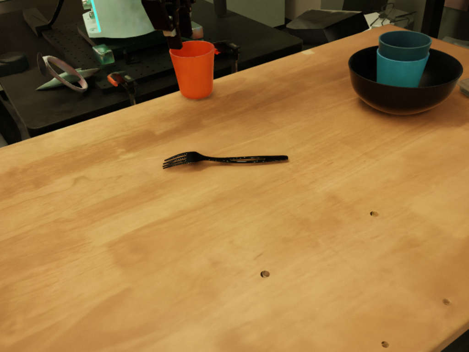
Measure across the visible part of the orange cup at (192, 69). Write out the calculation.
Physical size ≈ 10.6 cm
Opposite edges: (192, 40), (192, 99)
Size in pixels = 99 − 40 = 59 px
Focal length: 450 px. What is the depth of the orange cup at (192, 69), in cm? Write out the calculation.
Distance from the camera = focal length × physical size ÷ size in pixels = 450 × 10.6 ÷ 59 = 80.8 cm
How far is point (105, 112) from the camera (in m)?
0.809
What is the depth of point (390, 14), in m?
2.042
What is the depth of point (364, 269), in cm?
46.6
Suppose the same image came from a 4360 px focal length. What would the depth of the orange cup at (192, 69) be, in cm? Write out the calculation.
Distance from the camera = focal length × physical size ÷ size in pixels = 4360 × 10.6 ÷ 59 = 783.3 cm
